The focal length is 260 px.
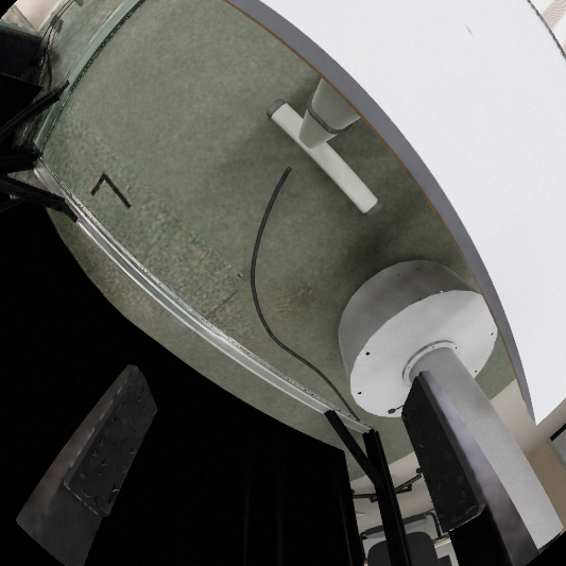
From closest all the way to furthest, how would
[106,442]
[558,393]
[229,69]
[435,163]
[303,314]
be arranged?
[106,442], [435,163], [558,393], [229,69], [303,314]

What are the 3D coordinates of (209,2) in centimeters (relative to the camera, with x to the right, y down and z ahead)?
(-24.8, -85.9, 45.5)

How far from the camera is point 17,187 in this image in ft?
1.669

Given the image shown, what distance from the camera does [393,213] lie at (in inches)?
29.72

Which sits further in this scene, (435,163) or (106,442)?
(435,163)

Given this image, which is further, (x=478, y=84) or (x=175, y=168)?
(x=175, y=168)

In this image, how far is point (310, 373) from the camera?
1044mm

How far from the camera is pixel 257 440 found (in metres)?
1.012

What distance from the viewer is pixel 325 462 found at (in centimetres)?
116.6

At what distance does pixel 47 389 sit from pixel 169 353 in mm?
541

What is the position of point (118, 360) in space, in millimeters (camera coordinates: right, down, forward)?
(-583, 284, 784)

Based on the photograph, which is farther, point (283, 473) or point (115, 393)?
point (283, 473)

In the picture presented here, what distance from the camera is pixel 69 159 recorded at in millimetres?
673

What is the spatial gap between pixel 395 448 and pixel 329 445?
1.612ft

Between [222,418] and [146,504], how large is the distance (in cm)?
50.1

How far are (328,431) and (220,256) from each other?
1.073m

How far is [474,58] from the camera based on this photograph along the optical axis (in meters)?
0.058

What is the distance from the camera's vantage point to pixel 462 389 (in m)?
0.486

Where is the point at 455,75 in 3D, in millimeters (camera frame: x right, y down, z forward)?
(67, -80, 64)

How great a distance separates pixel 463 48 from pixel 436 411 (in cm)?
13.6

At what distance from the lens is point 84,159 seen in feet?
2.225

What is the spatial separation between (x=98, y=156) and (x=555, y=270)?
1.081 metres

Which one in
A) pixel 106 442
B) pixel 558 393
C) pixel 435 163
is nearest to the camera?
pixel 106 442
